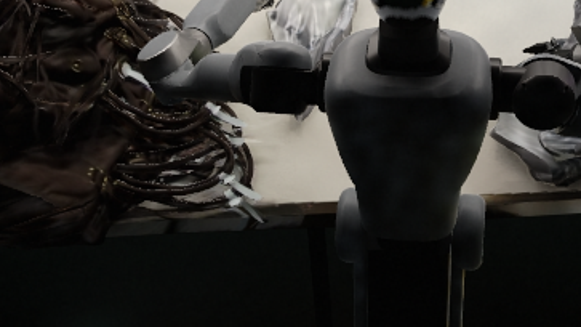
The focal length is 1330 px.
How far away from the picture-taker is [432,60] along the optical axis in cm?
215.1

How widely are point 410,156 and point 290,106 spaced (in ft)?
0.721

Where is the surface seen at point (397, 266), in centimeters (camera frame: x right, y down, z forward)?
(20.1, 19.4, 250.3)

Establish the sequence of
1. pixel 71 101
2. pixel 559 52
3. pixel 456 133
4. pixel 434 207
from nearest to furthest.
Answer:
pixel 456 133, pixel 434 207, pixel 559 52, pixel 71 101

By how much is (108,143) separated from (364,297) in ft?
2.138

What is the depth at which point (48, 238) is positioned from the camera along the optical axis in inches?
108.44

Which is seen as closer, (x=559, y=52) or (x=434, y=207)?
(x=434, y=207)

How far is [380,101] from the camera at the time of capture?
2.130 m

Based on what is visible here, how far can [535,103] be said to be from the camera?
217.8cm

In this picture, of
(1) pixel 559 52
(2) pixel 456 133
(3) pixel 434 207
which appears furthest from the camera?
(1) pixel 559 52

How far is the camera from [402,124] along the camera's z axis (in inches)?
84.38

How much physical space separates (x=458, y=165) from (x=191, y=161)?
0.761m

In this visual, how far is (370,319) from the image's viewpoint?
259.5 centimetres

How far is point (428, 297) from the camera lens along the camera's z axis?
2537mm

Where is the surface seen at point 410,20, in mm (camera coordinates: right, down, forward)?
(183, -219, 2061)

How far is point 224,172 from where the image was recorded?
9.233ft

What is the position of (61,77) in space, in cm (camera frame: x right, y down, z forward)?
(-48.5, -18.2, 280.2)

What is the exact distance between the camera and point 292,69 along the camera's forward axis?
7.395ft

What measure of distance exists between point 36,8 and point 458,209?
1000mm

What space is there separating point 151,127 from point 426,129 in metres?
0.856

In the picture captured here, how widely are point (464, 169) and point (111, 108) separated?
35.07 inches

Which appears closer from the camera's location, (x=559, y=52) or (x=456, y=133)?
(x=456, y=133)
